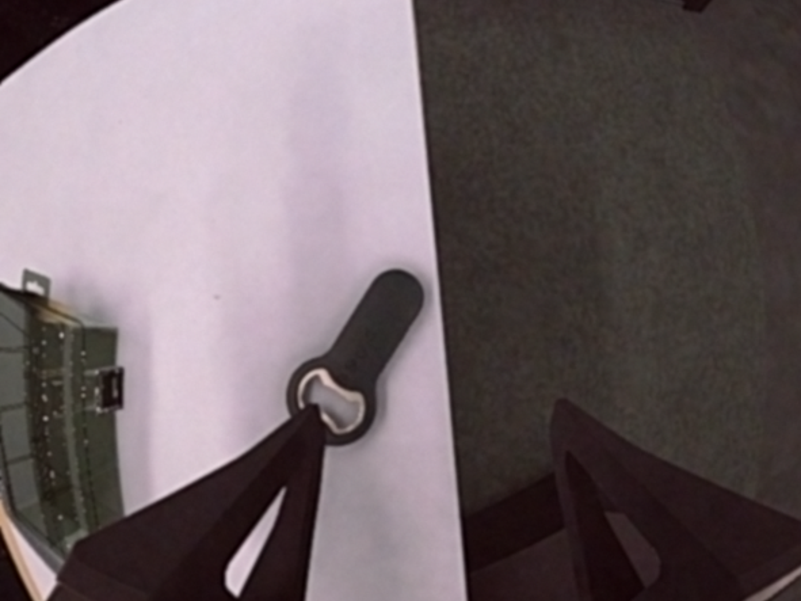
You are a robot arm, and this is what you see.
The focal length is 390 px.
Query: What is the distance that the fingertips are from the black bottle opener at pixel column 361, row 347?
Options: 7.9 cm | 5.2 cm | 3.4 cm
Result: 7.9 cm
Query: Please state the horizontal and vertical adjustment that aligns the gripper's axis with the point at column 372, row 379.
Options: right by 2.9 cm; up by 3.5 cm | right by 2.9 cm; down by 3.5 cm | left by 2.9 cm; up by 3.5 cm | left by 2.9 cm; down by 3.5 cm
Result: left by 2.9 cm; down by 3.5 cm
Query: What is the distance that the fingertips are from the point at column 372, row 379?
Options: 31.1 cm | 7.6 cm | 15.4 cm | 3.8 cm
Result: 7.6 cm
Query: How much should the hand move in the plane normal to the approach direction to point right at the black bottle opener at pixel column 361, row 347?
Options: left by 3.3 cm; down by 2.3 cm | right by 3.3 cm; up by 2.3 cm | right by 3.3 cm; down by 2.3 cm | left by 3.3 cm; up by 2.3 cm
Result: left by 3.3 cm; down by 2.3 cm
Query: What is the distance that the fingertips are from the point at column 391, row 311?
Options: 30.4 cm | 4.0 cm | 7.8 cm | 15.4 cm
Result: 7.8 cm
